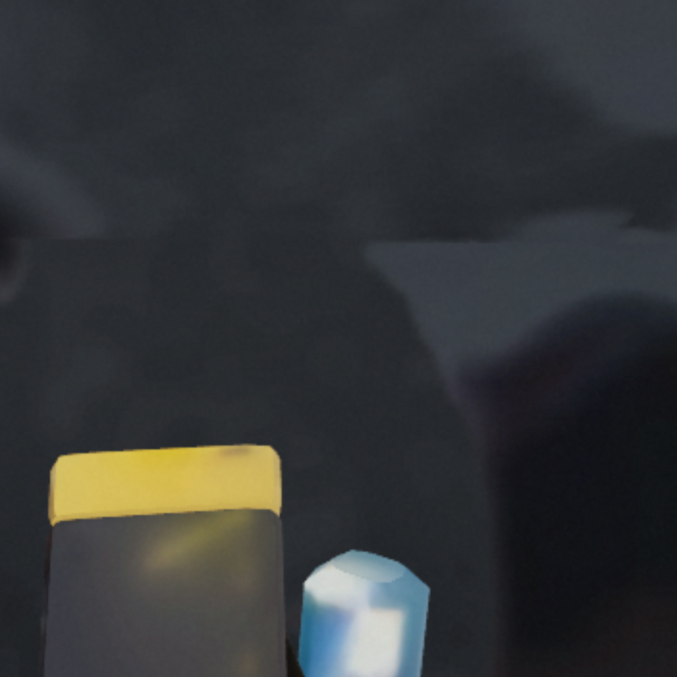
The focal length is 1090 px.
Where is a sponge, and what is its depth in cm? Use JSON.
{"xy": [132, 539], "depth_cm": 9.6}
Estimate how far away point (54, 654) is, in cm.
9.1
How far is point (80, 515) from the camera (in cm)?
9.7
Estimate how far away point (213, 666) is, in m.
0.09
